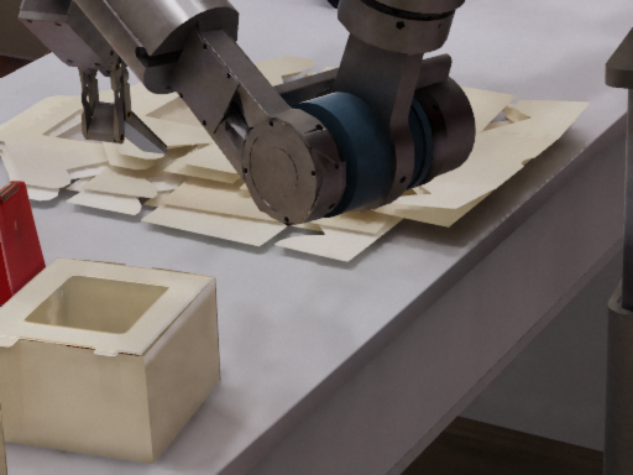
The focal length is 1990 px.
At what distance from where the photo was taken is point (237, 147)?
116.7 centimetres

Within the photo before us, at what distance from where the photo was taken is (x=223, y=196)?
1785 mm

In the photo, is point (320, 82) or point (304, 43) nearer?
point (320, 82)

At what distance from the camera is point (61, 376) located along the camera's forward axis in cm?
138.4

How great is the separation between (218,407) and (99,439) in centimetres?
10.5

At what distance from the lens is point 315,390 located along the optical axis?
1.487 m

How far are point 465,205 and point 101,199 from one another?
1.088 ft

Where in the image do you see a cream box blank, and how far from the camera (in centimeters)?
(508, 142), 183.3 centimeters

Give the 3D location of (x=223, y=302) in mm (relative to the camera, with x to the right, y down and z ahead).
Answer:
(-76, 53, 1619)

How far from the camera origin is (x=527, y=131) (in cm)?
185.2

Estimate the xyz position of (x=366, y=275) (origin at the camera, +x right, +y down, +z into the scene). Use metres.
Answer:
(0.042, 0.031, 1.655)

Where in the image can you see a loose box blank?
(240, 225)

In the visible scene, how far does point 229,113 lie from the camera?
118.3cm

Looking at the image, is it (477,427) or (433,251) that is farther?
(477,427)

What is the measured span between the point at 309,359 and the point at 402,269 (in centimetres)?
17.2

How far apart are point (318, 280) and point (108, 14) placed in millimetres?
517

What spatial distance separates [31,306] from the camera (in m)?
1.425

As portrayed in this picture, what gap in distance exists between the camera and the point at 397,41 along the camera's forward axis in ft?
3.650

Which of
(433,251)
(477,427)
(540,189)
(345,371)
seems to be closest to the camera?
(345,371)
